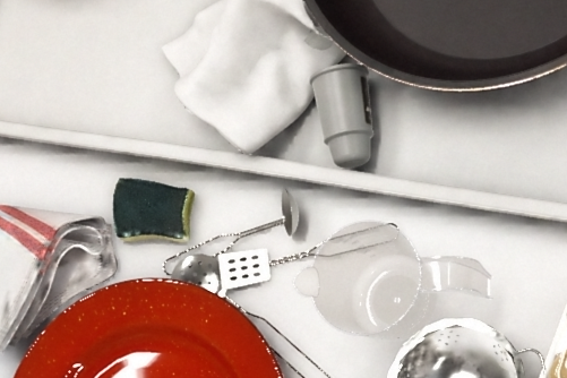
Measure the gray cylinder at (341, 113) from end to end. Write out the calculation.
Physical size ≈ 7.7 cm
Edge pixels: (338, 64), (345, 167)
Size in pixels = √((345 − 338)² + (167 − 64)²) = 103 px
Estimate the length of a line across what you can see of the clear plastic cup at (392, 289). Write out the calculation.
Physical size ≈ 7.3 cm
Edge pixels: (372, 338), (412, 242)
Size in pixels = √((412 − 372)² + (338 − 242)²) = 104 px
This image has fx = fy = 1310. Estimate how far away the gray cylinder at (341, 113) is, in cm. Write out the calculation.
Distance = focal length × physical size / size in pixels = 1310 × 7.7 / 103 = 97.9 cm
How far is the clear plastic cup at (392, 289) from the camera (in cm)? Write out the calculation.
Distance = focal length × physical size / size in pixels = 1310 × 7.3 / 104 = 92.0 cm
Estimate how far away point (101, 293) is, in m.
1.063
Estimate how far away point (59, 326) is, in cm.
107.3
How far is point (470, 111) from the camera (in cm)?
99.3
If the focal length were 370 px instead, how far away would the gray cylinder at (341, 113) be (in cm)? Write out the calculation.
Distance = focal length × physical size / size in pixels = 370 × 7.7 / 103 = 27.7 cm
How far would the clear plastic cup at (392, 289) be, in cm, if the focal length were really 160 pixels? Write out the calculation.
Distance = focal length × physical size / size in pixels = 160 × 7.3 / 104 = 11.2 cm
